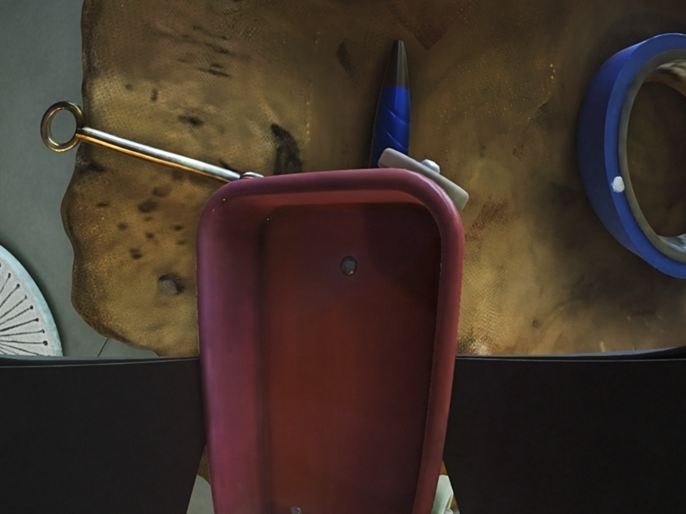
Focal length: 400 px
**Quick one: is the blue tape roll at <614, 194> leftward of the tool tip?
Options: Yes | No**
No

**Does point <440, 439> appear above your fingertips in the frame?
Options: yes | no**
no

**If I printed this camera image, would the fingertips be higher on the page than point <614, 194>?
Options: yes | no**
no

